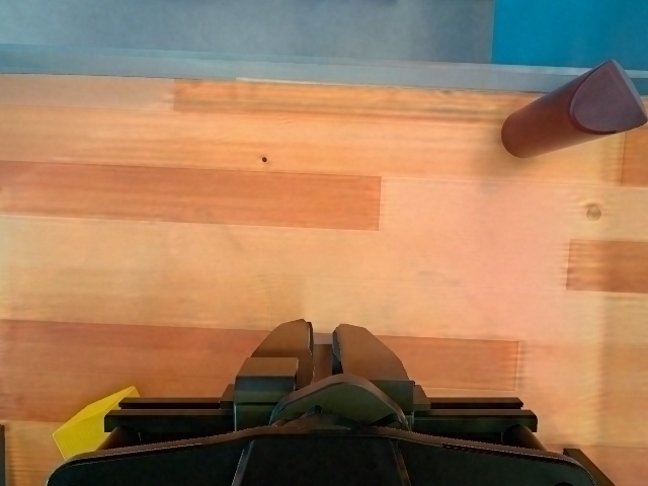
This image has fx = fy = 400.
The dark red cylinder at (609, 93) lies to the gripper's right.
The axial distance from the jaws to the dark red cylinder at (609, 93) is 18 millimeters.
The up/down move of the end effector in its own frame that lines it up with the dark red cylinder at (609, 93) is 94 millimeters up.
